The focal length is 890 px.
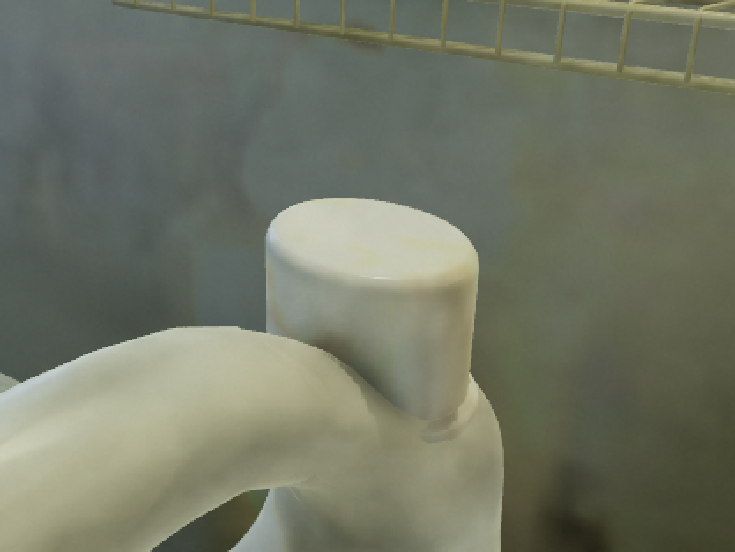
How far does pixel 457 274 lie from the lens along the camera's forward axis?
131 millimetres

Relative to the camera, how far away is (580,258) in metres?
0.59

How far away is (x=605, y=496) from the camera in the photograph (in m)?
0.63

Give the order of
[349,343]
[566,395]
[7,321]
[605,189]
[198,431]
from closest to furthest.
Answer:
[198,431], [349,343], [605,189], [566,395], [7,321]

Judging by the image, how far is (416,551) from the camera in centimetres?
14.0

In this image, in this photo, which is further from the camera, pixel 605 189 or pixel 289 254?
pixel 605 189

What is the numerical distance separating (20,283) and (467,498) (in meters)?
0.85

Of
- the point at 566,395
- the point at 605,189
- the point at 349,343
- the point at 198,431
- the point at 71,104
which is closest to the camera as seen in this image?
the point at 198,431

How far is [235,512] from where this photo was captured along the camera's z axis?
2.755ft

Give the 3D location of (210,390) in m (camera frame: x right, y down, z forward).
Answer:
(-0.017, 0.012, 0.098)

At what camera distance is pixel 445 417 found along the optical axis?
0.14 metres

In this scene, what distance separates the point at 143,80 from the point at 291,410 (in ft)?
2.23

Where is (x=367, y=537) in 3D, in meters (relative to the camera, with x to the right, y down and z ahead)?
(0.000, 0.040, 0.139)

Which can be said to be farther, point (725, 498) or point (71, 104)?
point (71, 104)

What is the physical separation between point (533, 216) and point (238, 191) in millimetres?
250

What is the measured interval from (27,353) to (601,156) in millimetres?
650

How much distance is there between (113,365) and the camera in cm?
9.4

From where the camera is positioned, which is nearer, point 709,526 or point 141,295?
point 709,526

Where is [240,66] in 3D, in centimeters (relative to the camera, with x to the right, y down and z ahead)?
(-9.8, -16.2, 68.3)

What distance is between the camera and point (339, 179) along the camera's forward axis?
667 millimetres

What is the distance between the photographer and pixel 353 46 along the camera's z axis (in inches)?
24.68

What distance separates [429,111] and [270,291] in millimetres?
491

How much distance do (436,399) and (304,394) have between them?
0.099 ft
